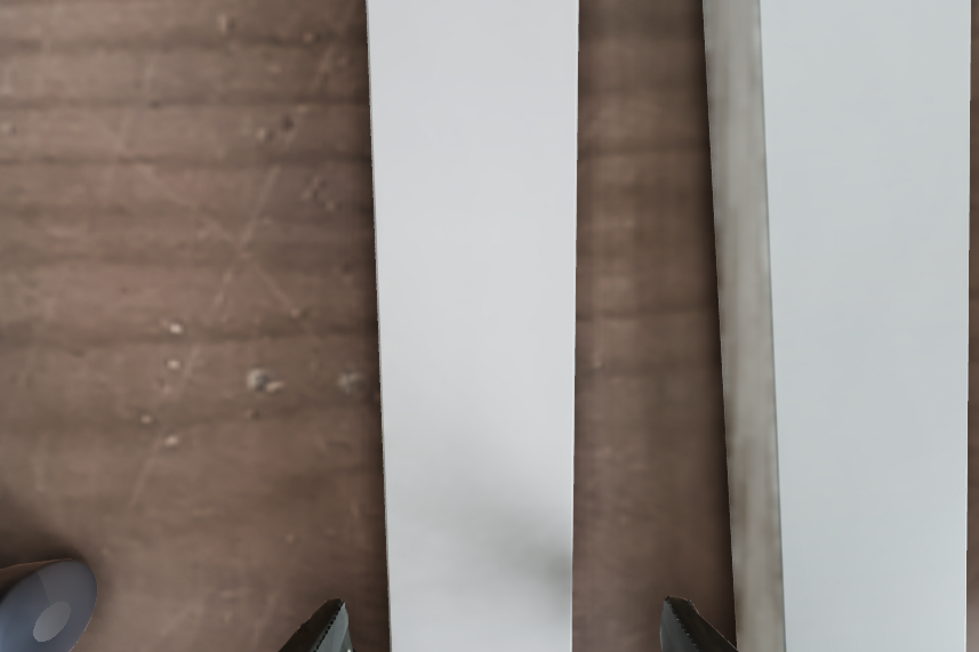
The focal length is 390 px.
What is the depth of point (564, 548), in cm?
8.6
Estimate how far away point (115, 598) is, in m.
0.108
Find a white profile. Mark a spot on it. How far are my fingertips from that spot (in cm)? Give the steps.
Where the fingertips would meet: pixel (503, 617), depth ≈ 8.8 cm
White profile: pixel (476, 188), depth ≈ 7.9 cm
Ahead = object depth - fingertip depth = 7.9 - 8.8 = -0.9 cm
Right of the fingertips ≈ -0.6 cm
Down from the fingertips ≈ -9.2 cm
Straight-line distance = sqrt(ahead^2 + right^2 + down^2) = sqrt((-0.9)^2 + (-0.6)^2 + (-9.2)^2) = 9.3 cm
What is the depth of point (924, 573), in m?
0.087
